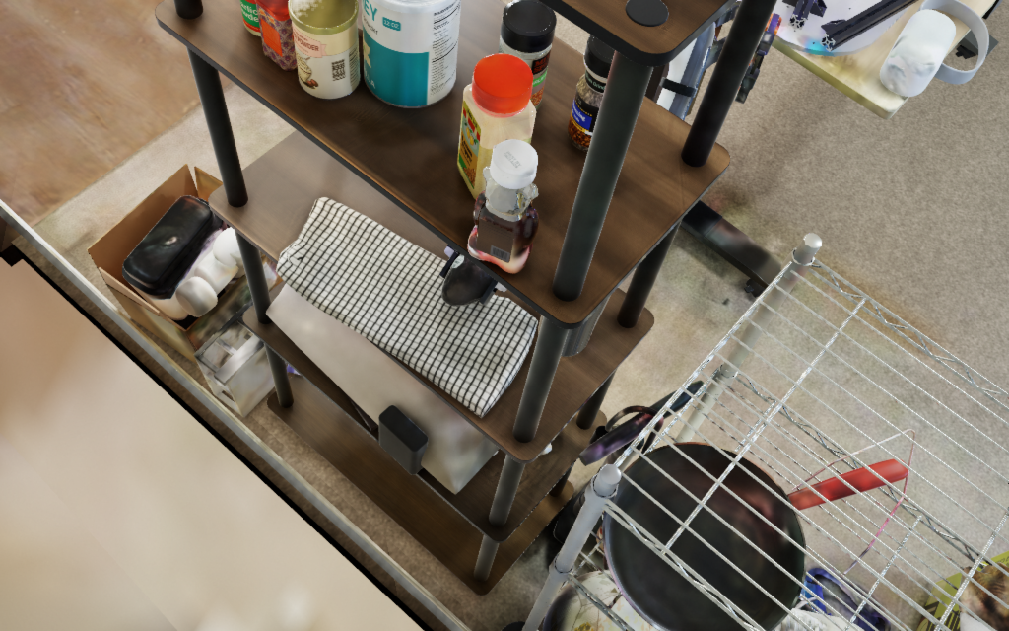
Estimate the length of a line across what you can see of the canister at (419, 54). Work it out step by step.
True size ≈ 9.7 cm
Edges: (363, 54), (456, 54)
Size in pixels = 456 − 363 = 93 px
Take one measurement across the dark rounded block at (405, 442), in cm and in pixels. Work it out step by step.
True size ≈ 9.3 cm
Edges: (378, 417), (421, 457)
Size in pixels = √((421 − 378)² + (457 − 417)²) = 59 px
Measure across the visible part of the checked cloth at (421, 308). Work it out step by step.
True size ≈ 36.5 cm
Edges: (302, 228), (517, 373)
Size in pixels = √((517 − 302)² + (373 − 228)²) = 259 px
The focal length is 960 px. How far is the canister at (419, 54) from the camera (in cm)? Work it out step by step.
Depth = focal length × true size / size in pixels = 960 × 9.7 / 93 = 100.1 cm
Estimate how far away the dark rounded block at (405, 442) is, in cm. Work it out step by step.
Depth = focal length × true size / size in pixels = 960 × 9.3 / 59 = 151.3 cm
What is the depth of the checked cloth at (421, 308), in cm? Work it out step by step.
Depth = focal length × true size / size in pixels = 960 × 36.5 / 259 = 135.3 cm
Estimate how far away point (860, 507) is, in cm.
197.8
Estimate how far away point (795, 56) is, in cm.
165.1
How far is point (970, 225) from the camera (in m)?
2.354
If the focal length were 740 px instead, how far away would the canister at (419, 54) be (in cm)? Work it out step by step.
Depth = focal length × true size / size in pixels = 740 × 9.7 / 93 = 77.2 cm
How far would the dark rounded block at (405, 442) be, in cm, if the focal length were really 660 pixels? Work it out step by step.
Depth = focal length × true size / size in pixels = 660 × 9.3 / 59 = 104.0 cm
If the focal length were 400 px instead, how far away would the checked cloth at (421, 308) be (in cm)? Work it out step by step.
Depth = focal length × true size / size in pixels = 400 × 36.5 / 259 = 56.4 cm
